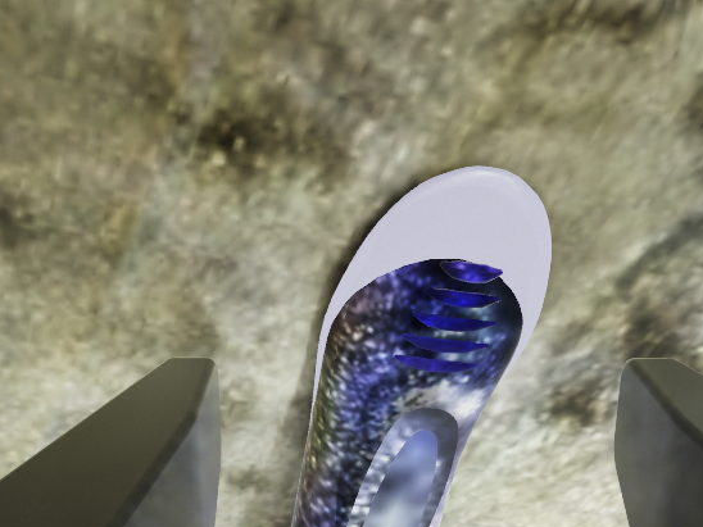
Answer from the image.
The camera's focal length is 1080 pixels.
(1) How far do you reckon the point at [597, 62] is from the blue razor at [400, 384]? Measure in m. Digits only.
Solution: 0.034
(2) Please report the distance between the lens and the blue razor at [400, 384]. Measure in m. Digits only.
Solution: 0.098
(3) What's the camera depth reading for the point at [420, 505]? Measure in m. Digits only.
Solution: 0.101
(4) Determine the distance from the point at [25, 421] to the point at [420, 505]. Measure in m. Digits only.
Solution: 0.041
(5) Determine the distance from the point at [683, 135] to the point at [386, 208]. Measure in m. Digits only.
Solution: 0.025
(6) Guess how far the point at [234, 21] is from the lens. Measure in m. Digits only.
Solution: 0.078
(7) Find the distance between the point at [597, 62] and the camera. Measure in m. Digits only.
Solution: 0.082
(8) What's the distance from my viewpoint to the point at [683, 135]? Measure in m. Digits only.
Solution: 0.088
